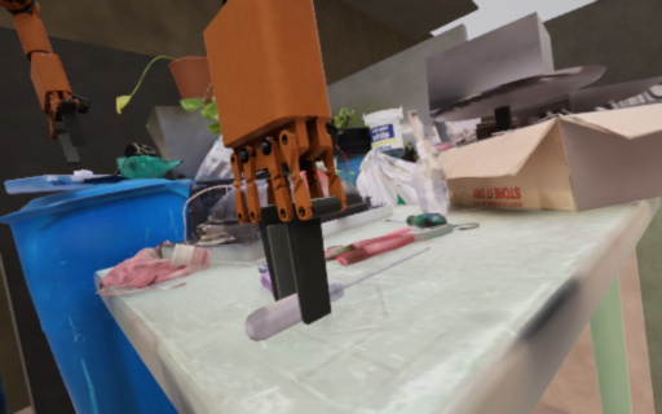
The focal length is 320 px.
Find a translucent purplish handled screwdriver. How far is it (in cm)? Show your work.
Pixel: (266, 317)
Edges: (245, 331), (299, 308)
Size in pixels = sqrt((299 - 245)^2 + (331 - 308)^2) = 59 px
Physical size: about 3.6 cm
Depth = focal length * physical size / size in pixels = 320 * 3.6 / 59 = 19.5 cm
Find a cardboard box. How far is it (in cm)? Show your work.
Pixel: (512, 163)
Edges: (547, 119), (559, 212)
Size in pixels = sqrt((559 - 547)^2 + (212 - 119)^2) = 94 px
Physical size: about 15.0 cm
Depth = focal length * physical size / size in pixels = 320 * 15.0 / 94 = 51.1 cm
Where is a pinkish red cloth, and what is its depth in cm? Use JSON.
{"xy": [137, 272], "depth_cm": 52.1}
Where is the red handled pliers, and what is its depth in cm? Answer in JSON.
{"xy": [376, 245], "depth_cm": 41.0}
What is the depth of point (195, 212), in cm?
74.0
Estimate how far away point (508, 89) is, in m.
1.10
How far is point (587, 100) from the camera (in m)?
1.42
